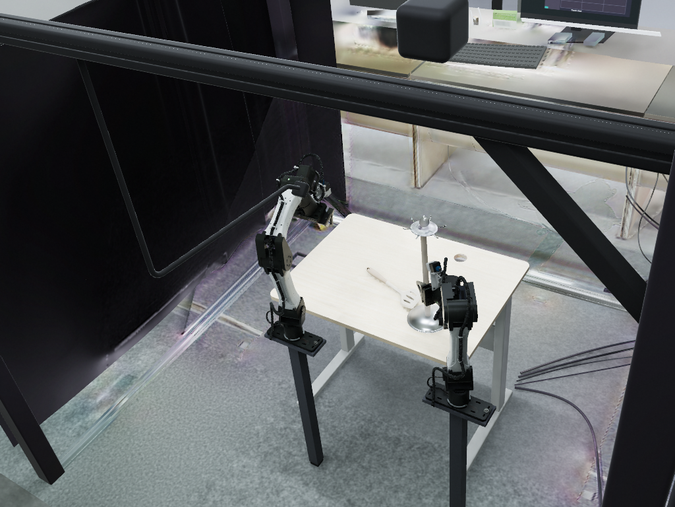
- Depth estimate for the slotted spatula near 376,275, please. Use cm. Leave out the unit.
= 273
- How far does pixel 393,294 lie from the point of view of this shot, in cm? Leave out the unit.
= 266
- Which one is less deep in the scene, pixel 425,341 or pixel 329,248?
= pixel 425,341
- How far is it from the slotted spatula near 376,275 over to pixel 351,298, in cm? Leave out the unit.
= 14
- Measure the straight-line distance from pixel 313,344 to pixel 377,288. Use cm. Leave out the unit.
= 38
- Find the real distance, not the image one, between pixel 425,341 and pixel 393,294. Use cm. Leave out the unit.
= 27
